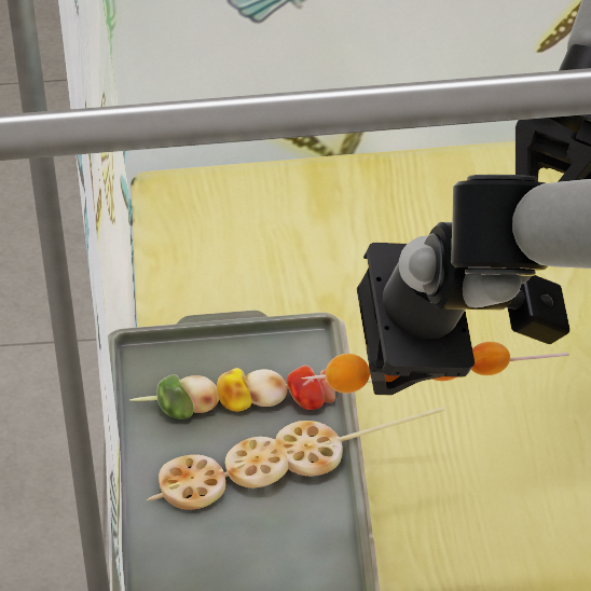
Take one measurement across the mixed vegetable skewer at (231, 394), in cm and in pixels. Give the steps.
Real size: about 3.2 cm
Edges: (230, 371), (233, 410)
Apparent size = sqrt((233 - 230)^2 + (410 - 371)^2) = 39 px
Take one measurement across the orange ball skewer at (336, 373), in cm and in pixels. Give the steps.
Real size: about 2.7 cm
Edges: (329, 362), (349, 393)
Apparent size = sqrt((349 - 329)^2 + (393 - 362)^2) = 37 px
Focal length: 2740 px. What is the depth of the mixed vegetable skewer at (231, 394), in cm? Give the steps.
Distance from the camera = focal length * real size / apparent size = 2740 * 3.2 / 39 = 224.8 cm
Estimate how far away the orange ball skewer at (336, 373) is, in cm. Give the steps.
Distance from the camera = focal length * real size / apparent size = 2740 * 2.7 / 37 = 199.9 cm
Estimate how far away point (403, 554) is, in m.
2.153
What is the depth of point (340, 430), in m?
2.169
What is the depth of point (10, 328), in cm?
357.2
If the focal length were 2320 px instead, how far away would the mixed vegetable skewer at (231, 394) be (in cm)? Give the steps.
Distance from the camera = focal length * real size / apparent size = 2320 * 3.2 / 39 = 190.4 cm
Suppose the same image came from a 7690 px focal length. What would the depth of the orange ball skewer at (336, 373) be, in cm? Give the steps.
Distance from the camera = focal length * real size / apparent size = 7690 * 2.7 / 37 = 561.2 cm
